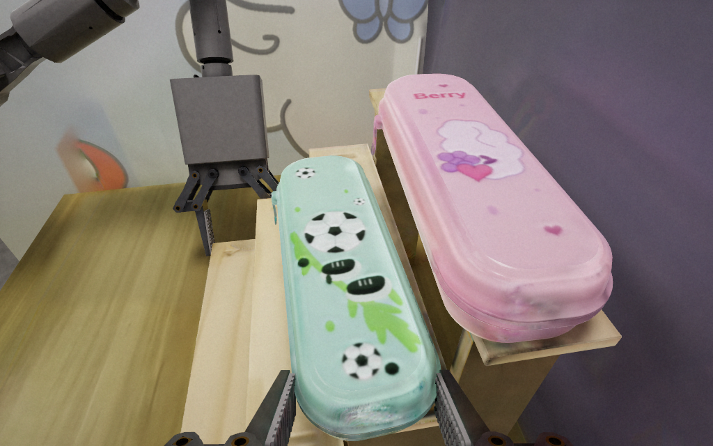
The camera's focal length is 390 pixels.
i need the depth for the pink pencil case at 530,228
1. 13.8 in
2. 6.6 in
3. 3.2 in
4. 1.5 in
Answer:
2
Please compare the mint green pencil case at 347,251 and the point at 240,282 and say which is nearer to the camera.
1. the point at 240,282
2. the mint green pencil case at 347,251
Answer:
2
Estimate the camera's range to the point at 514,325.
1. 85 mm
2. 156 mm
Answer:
2
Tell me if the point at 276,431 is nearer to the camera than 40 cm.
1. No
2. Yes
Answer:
2
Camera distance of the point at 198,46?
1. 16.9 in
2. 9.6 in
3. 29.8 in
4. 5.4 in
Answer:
1
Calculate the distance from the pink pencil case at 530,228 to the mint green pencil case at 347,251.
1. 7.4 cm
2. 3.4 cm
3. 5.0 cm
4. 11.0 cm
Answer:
4
